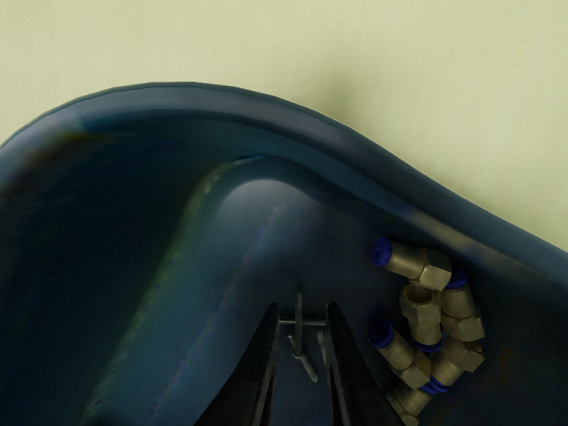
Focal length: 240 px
The distance separating the thin silver screw located at (298, 326) and the pipe connector located at (415, 374) is roughly 0.05 meters.
Along the camera's viewing axis, the thin silver screw located at (298, 326) is 0.11 meters out.
